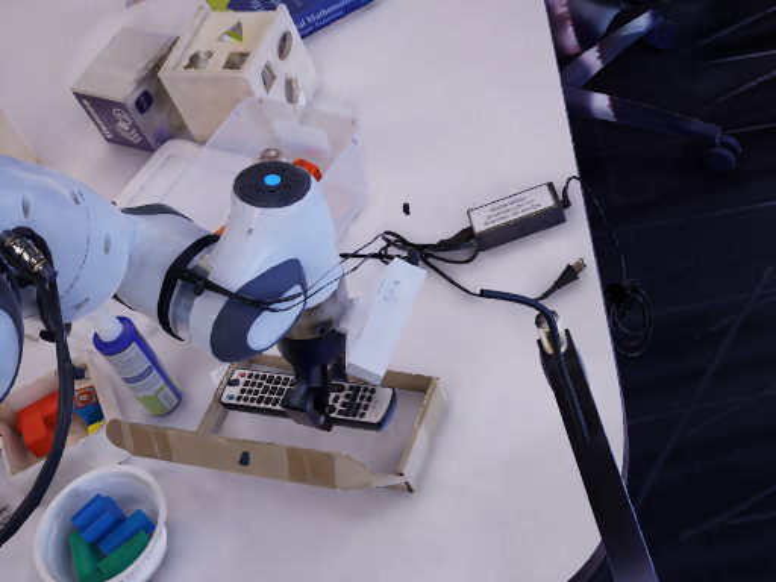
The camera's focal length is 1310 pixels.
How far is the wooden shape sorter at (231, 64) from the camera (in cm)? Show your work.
Actual size ≈ 19.9 cm
Endpoints: (165, 89), (301, 39)
Size in pixels = √((301 - 165)² + (89 - 39)²) = 145 px
Distance from the camera = focal length · actual size / size in pixels = 1310 · 19.9 / 145 = 179.8 cm
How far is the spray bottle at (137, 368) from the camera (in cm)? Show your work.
Actual size ≈ 5.1 cm
Endpoints: (121, 381), (157, 354)
Size in pixels = √((157 - 121)² + (381 - 354)²) = 45 px
Distance from the camera = focal length · actual size / size in pixels = 1310 · 5.1 / 45 = 148.5 cm
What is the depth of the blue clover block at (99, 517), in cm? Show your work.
Actual size ≈ 5.0 cm
Endpoints: (80, 535), (115, 503)
Size in pixels = √((115 - 80)² + (535 - 503)²) = 47 px
Distance from the camera = focal length · actual size / size in pixels = 1310 · 5.0 / 47 = 139.4 cm
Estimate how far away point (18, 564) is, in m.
1.482
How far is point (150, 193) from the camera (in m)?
1.812
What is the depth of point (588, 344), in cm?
143.0
